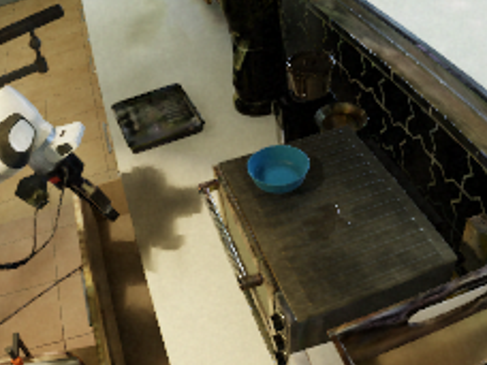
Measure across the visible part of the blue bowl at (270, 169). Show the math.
True span ≈ 11.5 cm
Edge pixels: (247, 169), (307, 169)
Apparent span = 307 − 247 = 60 px
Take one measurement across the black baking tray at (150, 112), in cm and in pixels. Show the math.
True span ≈ 24.7 cm
Edge pixels: (121, 130), (194, 105)
Apparent span = √((194 − 121)² + (130 − 105)²) = 77 px
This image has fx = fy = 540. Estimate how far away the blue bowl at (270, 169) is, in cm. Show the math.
Distance from the camera = focal length × true span / apparent span = 540 × 11.5 / 60 = 103.5 cm
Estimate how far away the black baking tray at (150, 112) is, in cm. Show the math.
Distance from the camera = focal length × true span / apparent span = 540 × 24.7 / 77 = 173.2 cm
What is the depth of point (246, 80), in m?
1.591
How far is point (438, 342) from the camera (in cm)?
67.0
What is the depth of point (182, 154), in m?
1.562
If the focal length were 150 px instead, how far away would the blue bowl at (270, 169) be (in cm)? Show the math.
Distance from the camera = focal length × true span / apparent span = 150 × 11.5 / 60 = 28.8 cm
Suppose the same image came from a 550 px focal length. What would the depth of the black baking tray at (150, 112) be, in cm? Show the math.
Distance from the camera = focal length × true span / apparent span = 550 × 24.7 / 77 = 176.4 cm
